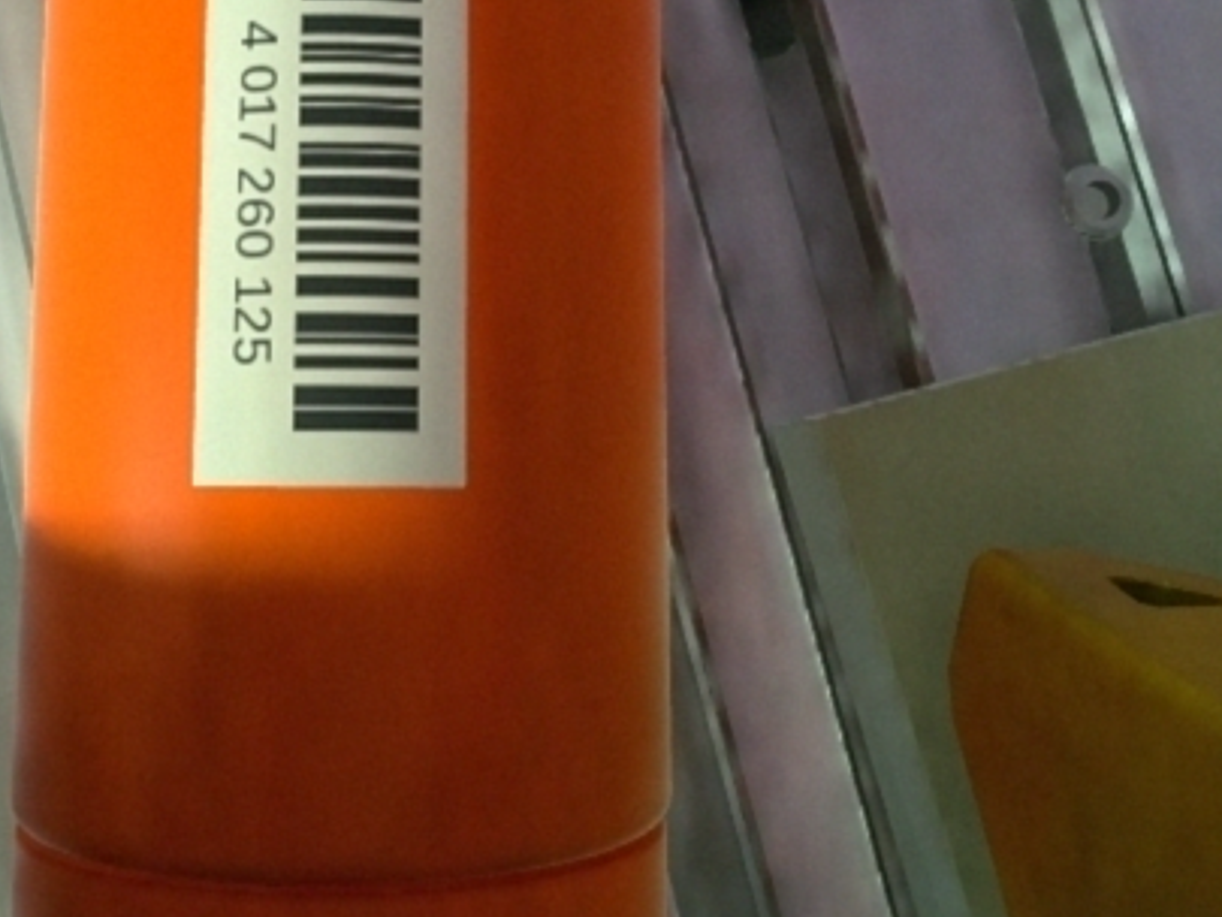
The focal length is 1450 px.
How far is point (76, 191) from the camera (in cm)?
9.9
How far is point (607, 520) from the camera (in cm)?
9.7
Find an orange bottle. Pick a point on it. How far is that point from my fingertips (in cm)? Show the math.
Where the fingertips would meet: at (373, 615), depth ≈ 10.1 cm
Orange bottle: at (260, 312), depth ≈ 9.0 cm
Ahead = object depth - fingertip depth = 9.0 - 10.1 = -1.1 cm
Right of the fingertips ≈ -0.6 cm
Down from the fingertips ≈ -2.1 cm
Total distance = sqrt(ahead^2 + right^2 + down^2) = sqrt((-1.1)^2 + (-0.6)^2 + (-2.1)^2) = 2.4 cm
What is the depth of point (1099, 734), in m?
0.08
